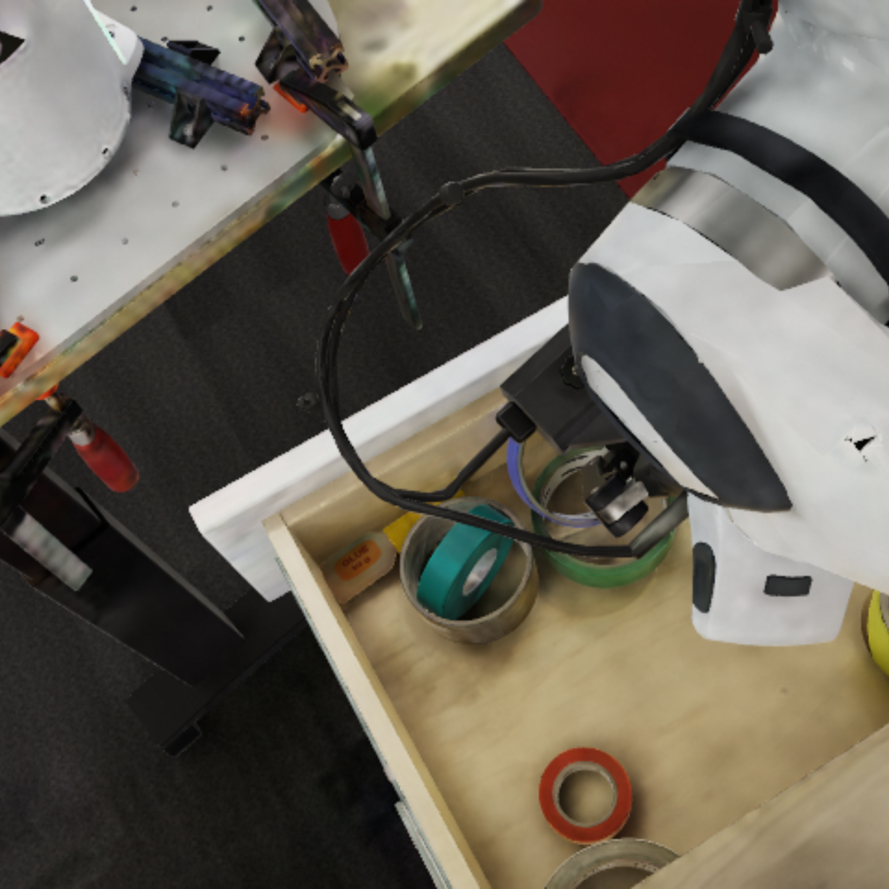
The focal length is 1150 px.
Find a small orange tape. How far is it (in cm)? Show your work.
Position in the image: (578, 762)
Endpoints: (585, 746), (585, 844)
Size in the image = 844 - 746 = 98 px
Real size ≈ 5.3 cm
Distance = focal length · real size / size in the image = 1150 · 5.3 / 98 = 62.2 cm
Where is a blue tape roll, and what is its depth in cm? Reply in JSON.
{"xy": [523, 488], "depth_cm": 68.5}
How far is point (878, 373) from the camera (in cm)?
34.5
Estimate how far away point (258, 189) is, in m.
0.744
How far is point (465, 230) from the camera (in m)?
1.707
